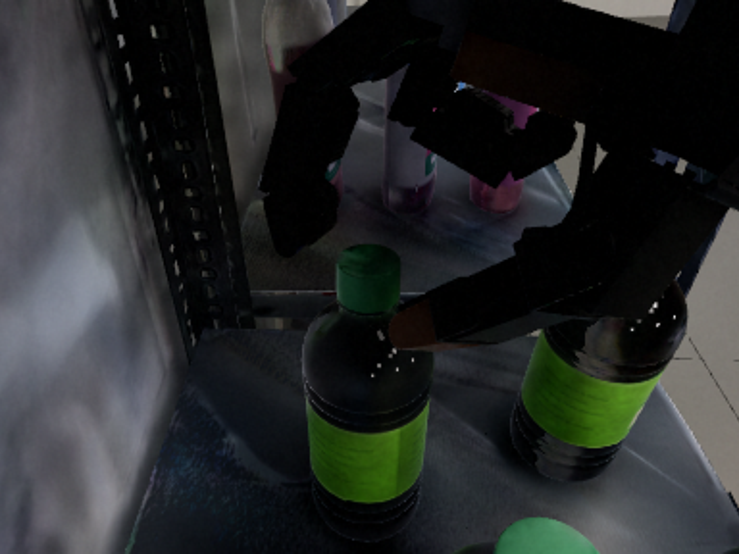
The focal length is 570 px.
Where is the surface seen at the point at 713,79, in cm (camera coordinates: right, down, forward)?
(9.0, -5.2, 15.6)

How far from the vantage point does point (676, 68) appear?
0.164 m

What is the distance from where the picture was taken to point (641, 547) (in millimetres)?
359

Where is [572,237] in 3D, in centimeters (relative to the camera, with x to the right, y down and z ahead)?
(6.0, -1.2, 17.3)

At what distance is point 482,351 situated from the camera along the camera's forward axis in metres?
0.487

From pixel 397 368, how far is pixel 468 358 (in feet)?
0.722

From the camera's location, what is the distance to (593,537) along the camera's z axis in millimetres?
362

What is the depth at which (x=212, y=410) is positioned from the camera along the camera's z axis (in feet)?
1.413

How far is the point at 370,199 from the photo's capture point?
69.0cm

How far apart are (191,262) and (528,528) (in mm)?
361

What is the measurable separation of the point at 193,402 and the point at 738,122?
0.392 metres

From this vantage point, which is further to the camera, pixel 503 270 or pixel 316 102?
pixel 316 102

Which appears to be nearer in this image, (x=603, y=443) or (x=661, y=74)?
(x=661, y=74)

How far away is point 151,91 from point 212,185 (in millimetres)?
78

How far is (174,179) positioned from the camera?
41.3cm

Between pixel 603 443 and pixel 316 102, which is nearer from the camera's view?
pixel 316 102

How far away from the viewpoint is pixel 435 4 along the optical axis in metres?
0.209
